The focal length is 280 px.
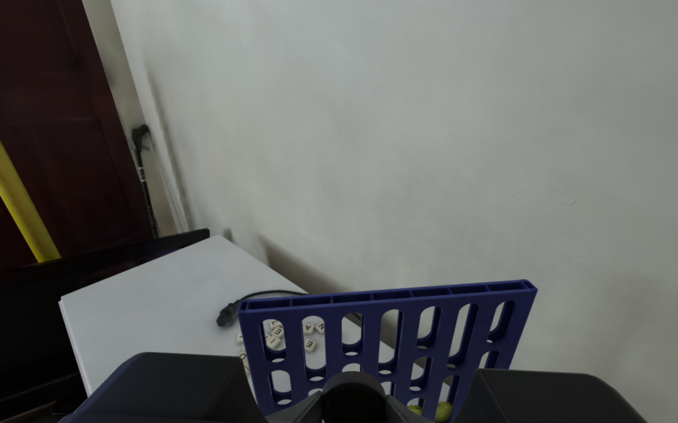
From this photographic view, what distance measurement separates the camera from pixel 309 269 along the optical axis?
2.376 ft

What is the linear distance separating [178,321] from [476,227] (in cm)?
54.9

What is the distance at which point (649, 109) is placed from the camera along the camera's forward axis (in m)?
0.24

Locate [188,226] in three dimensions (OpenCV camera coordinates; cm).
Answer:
(-76.2, 7.4, 143.4)

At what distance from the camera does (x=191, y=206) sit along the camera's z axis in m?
1.29

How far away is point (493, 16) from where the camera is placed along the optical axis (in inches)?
11.65

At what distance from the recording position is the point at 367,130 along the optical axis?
0.46 meters

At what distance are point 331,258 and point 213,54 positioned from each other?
1.970 ft

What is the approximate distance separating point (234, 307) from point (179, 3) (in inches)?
32.16

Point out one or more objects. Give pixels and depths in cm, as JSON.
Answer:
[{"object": "black power cable", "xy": [226, 313], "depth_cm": 52.5}, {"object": "black stick", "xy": [138, 139], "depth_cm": 136.4}]

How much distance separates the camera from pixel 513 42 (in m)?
0.29

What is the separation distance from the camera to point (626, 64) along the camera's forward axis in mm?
242

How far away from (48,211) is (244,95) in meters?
1.22

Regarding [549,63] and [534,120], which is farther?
[534,120]

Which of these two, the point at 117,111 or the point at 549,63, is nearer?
the point at 549,63

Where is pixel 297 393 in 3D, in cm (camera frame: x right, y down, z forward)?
(-4.1, 17.8, 27.6)

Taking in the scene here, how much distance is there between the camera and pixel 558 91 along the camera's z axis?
279 mm

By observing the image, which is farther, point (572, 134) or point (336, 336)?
point (572, 134)
